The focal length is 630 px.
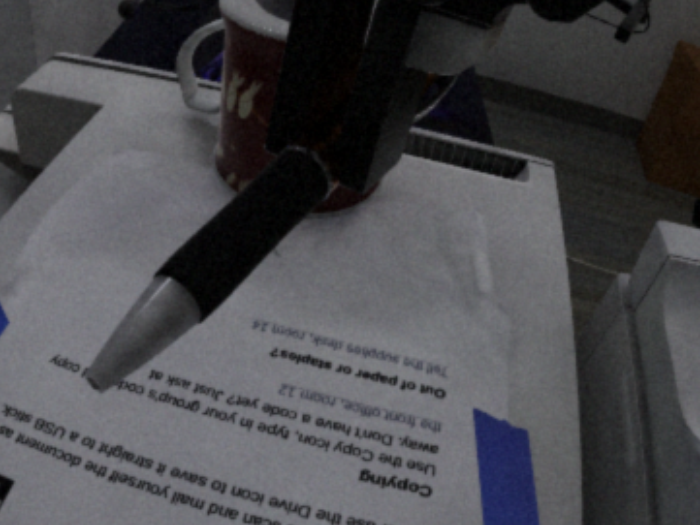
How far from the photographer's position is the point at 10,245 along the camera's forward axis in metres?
0.26

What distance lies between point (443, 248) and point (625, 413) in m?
0.11

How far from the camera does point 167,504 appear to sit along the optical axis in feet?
0.62

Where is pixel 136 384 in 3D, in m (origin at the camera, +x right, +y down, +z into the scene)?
(-0.078, 0.046, 0.221)

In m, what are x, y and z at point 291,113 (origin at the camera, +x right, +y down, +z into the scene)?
(-0.011, -0.028, 0.113)

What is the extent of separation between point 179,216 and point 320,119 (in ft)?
0.61

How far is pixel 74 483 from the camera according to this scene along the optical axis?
188 mm

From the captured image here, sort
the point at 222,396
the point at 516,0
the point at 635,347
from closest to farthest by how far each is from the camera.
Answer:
the point at 516,0 < the point at 222,396 < the point at 635,347

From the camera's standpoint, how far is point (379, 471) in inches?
8.36

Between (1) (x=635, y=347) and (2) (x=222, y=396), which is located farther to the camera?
(1) (x=635, y=347)

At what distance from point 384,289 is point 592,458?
0.398 feet

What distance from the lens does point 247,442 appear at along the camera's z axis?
21.2 cm

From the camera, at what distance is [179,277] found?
8.6cm

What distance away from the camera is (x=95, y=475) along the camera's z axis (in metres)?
0.19

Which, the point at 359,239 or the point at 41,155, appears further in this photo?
the point at 41,155

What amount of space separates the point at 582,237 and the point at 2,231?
1.91 m

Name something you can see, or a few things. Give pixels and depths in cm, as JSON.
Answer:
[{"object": "pen", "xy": [268, 219], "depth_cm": 9.9}]

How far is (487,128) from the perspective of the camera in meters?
0.86
